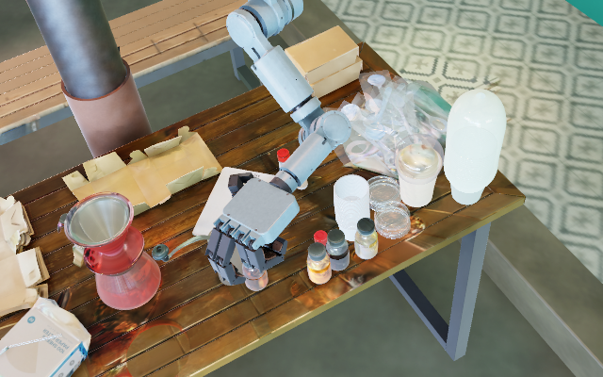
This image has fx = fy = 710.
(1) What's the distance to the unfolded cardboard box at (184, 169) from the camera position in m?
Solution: Looks like 1.55 meters.
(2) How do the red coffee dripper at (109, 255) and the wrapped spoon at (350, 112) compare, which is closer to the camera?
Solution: The red coffee dripper is nearer the lens.
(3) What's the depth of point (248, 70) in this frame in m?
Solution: Roughly 2.77 meters from the viewpoint.
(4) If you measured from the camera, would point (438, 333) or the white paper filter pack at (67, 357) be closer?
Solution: Pretty sure it's the white paper filter pack at (67, 357).
